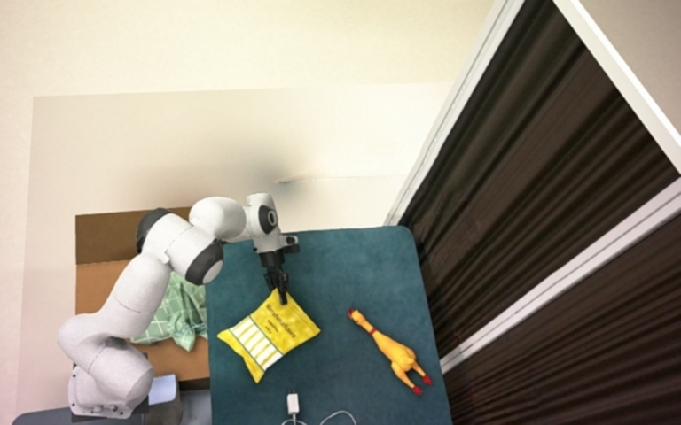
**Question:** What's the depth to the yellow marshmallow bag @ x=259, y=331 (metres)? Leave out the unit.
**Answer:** 1.85

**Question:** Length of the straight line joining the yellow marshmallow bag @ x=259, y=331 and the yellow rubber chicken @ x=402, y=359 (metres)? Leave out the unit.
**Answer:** 0.44

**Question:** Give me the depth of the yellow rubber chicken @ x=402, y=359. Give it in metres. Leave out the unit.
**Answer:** 1.91

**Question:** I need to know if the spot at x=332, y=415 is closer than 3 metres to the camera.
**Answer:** yep

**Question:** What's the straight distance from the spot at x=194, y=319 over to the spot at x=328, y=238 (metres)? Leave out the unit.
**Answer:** 0.52

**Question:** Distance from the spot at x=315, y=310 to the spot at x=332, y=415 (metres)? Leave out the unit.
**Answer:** 0.33

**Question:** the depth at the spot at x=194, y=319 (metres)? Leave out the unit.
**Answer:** 2.09

